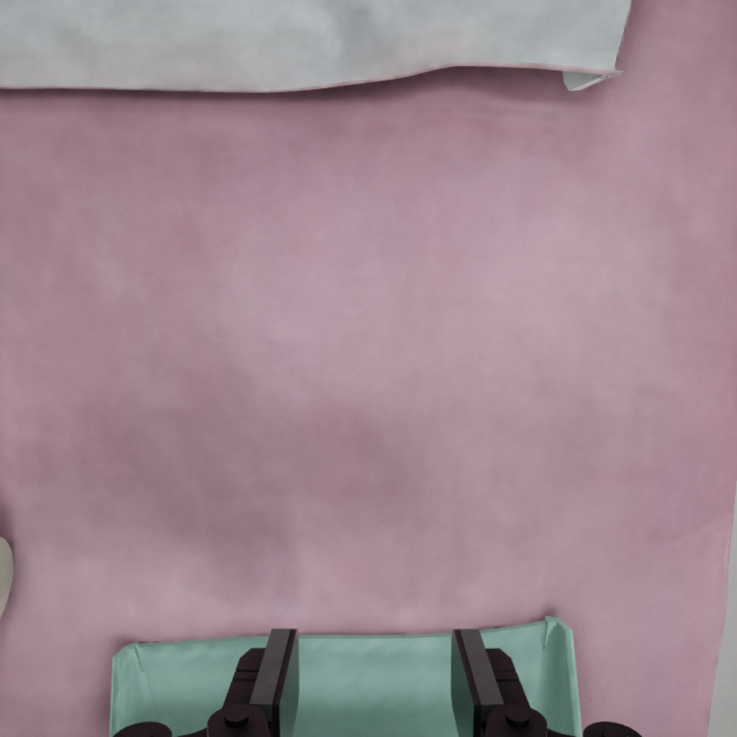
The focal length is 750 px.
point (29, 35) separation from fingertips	190 mm
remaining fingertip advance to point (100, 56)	26 mm
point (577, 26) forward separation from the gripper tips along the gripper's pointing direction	18 mm
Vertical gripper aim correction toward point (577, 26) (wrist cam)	up
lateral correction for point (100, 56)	left
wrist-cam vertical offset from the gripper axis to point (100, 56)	up 160 mm
